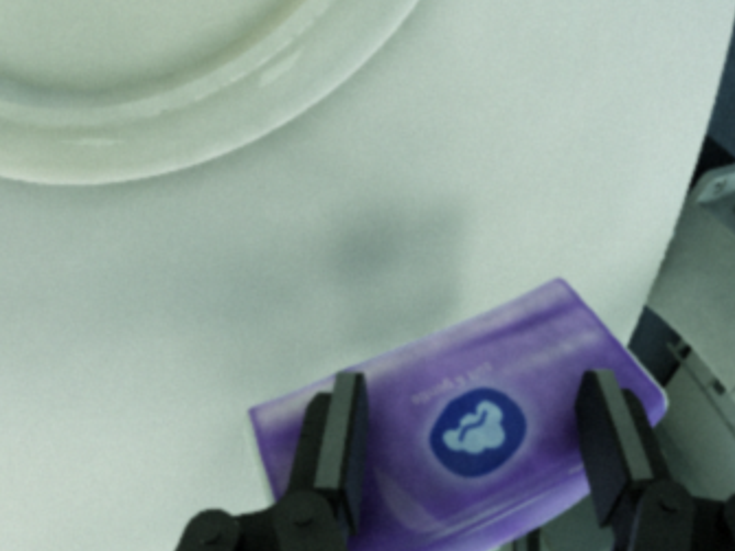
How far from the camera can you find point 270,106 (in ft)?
0.387

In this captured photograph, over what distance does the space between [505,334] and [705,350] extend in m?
0.301

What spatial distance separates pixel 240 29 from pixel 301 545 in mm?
107

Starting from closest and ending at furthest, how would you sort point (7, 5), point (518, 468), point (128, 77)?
1. point (7, 5)
2. point (128, 77)
3. point (518, 468)

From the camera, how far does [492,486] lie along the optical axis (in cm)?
11.3

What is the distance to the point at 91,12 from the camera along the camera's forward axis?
8.0 cm

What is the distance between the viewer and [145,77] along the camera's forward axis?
0.096 meters

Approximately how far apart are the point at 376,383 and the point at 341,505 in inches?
1.90

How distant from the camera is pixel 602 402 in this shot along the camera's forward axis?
0.104m

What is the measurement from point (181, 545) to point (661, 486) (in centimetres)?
9.9

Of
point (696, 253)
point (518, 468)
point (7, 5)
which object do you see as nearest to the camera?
point (7, 5)

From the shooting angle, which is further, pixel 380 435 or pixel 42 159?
pixel 380 435

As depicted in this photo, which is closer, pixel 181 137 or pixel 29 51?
pixel 29 51

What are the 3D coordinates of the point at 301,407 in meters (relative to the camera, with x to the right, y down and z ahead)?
(-0.020, 0.038, 0.137)

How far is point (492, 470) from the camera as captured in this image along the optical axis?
0.115 m

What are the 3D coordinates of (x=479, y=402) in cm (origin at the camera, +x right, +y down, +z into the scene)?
(3.1, 3.6, 13.0)

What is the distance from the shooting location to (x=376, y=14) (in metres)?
0.109

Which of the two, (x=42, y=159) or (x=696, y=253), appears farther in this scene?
(x=696, y=253)

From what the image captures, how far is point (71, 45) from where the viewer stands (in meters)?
0.083

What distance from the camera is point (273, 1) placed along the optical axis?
95mm

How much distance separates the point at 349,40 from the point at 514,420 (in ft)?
0.357

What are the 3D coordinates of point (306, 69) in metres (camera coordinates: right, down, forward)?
(-0.016, -0.051, 0.112)

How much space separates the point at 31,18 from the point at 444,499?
14.6 centimetres
